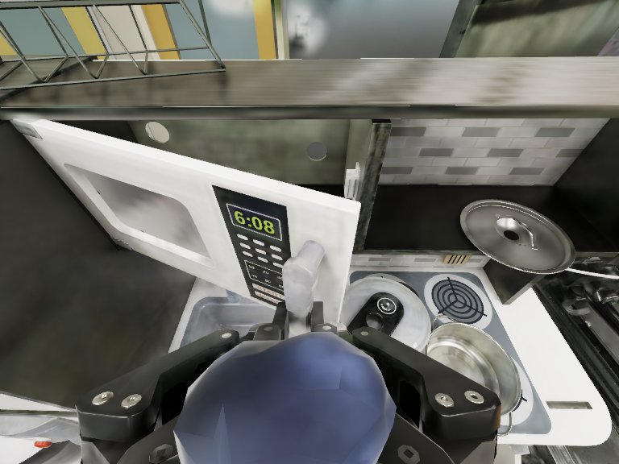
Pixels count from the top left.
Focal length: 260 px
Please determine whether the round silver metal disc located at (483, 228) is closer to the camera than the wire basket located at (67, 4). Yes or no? No
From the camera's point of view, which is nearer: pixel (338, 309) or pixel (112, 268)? Pixel (338, 309)
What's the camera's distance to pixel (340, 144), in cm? Roughly 33.6 centimetres
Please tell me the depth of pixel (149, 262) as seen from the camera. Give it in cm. Roughly 36.8 centimetres
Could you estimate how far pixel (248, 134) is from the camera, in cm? Roughly 32.9 centimetres
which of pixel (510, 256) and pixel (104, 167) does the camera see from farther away Pixel (510, 256)
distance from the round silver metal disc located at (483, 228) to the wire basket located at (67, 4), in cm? Roughly 45.1 centimetres
